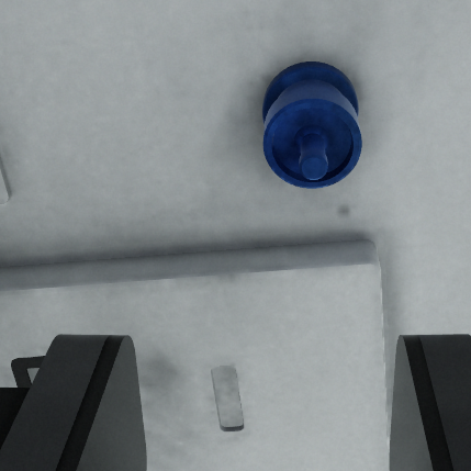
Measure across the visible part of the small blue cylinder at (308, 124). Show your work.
True size ≈ 1.3 cm
Endpoints: (264, 126), (358, 123)
Apparent size = √((358 − 264)² + (126 − 123)²) = 94 px
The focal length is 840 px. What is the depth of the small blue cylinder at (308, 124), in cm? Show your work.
Depth = focal length × true size ÷ apparent size = 840 × 1.3 ÷ 94 = 11.6 cm
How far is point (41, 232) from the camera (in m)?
0.14
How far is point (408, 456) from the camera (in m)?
0.08
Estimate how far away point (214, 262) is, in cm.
13.4
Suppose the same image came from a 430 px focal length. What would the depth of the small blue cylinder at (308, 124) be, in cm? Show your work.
Depth = focal length × true size ÷ apparent size = 430 × 1.3 ÷ 94 = 5.9 cm
